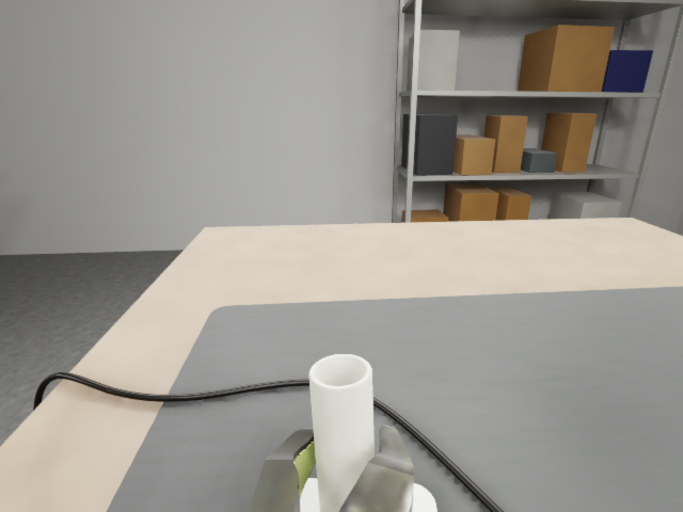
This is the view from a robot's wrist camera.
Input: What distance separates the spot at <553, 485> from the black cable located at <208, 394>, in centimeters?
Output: 20
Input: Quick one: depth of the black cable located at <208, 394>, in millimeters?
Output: 257
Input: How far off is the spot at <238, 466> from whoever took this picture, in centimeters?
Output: 21
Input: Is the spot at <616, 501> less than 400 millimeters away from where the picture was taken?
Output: Yes.
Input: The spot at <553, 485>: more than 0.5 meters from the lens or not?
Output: No.
